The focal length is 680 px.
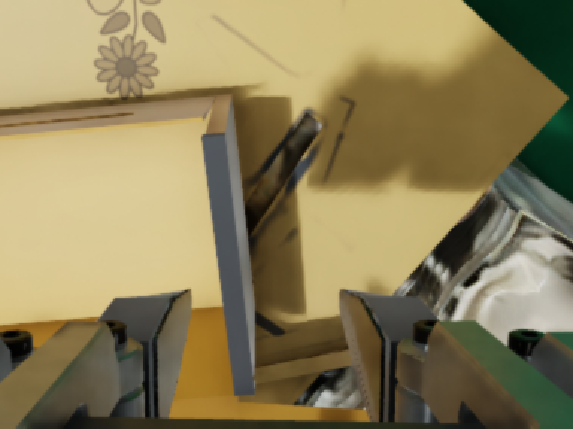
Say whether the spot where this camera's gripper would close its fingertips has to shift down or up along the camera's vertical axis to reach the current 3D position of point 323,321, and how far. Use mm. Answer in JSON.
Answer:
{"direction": "down", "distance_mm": 24}

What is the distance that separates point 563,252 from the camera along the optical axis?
253 mm

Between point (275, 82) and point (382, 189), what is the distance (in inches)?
2.33

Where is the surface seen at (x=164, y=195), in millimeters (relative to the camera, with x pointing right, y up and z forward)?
(-47, 7, 263)

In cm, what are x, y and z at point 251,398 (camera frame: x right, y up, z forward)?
(-1.5, -8.1, 29.9)

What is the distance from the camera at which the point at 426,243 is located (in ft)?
0.900

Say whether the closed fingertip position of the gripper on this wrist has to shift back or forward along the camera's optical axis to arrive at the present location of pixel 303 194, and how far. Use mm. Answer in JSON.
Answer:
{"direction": "forward", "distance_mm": 100}

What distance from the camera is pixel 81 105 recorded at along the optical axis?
251 mm

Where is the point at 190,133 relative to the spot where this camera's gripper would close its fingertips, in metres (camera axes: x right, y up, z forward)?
(-0.031, 0.052, 0.088)

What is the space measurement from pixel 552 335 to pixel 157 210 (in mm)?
199

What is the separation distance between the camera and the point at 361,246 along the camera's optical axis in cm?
27.5

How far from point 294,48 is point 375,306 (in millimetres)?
144

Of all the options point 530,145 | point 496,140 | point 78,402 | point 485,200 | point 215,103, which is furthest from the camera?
point 530,145

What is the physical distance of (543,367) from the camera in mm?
87

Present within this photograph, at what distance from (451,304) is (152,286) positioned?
4.67 inches

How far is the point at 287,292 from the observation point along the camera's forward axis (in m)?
0.281

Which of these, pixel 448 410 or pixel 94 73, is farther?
pixel 94 73

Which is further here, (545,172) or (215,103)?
(545,172)

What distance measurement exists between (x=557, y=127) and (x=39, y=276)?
0.317m

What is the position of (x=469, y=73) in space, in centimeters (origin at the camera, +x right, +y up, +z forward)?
(6.7, 5.2, 25.2)

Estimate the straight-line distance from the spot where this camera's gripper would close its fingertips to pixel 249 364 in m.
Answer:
0.062

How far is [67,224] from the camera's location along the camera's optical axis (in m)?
0.266

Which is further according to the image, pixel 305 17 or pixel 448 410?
pixel 305 17

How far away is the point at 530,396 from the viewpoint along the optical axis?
67 mm

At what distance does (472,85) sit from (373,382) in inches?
6.45

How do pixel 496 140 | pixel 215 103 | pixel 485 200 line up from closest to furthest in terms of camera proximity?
1. pixel 215 103
2. pixel 496 140
3. pixel 485 200

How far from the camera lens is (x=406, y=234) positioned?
273 millimetres
